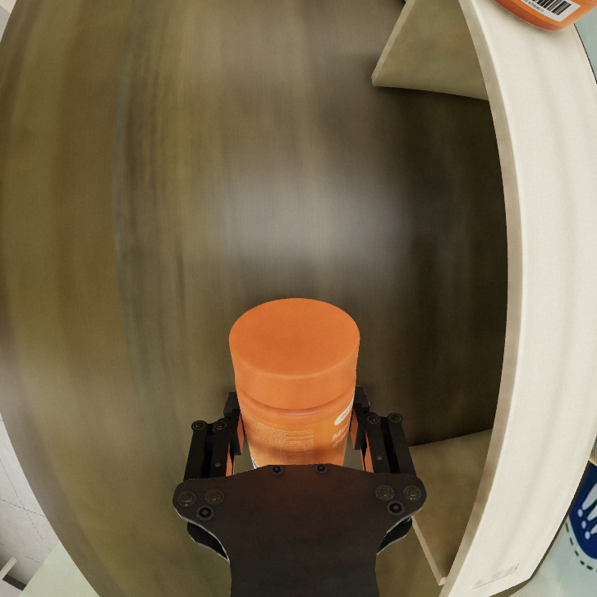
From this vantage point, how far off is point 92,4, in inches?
About 6.1 inches.
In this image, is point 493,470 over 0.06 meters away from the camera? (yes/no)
yes
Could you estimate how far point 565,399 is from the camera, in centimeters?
Looks like 7.5 centimeters.
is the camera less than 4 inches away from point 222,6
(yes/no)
no
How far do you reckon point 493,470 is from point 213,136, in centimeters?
It comes to 21.5 centimeters.
